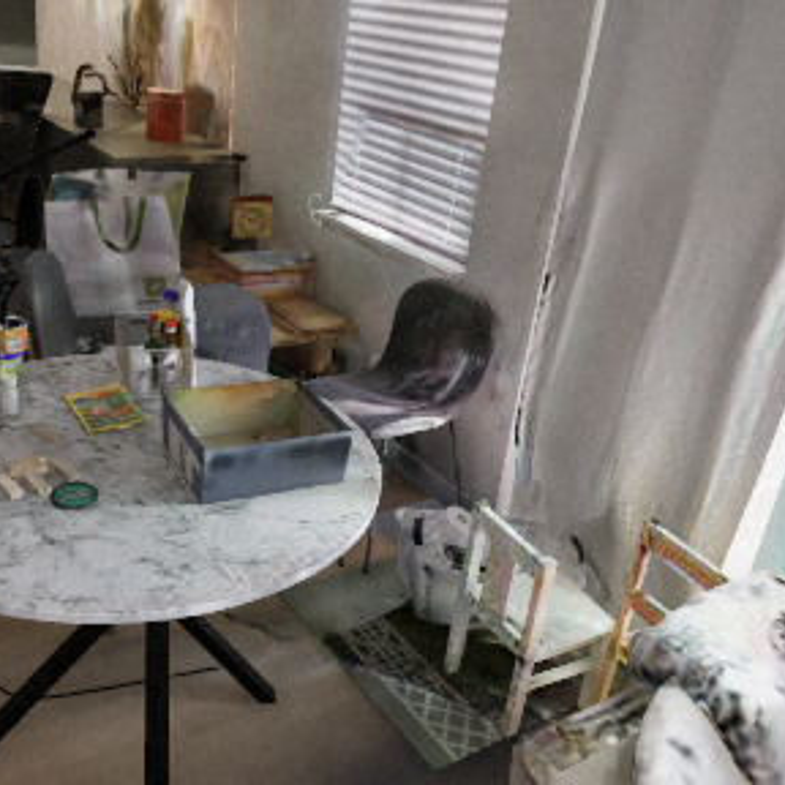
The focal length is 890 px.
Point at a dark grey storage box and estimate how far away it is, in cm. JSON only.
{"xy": [233, 423], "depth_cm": 193.4}
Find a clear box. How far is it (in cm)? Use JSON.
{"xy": [143, 374], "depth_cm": 203.0}
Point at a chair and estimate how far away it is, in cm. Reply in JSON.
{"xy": [429, 331], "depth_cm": 297.9}
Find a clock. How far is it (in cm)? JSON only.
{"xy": [246, 224], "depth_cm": 387.4}
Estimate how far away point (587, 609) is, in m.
2.245
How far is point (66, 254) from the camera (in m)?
3.124
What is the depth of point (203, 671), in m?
2.320
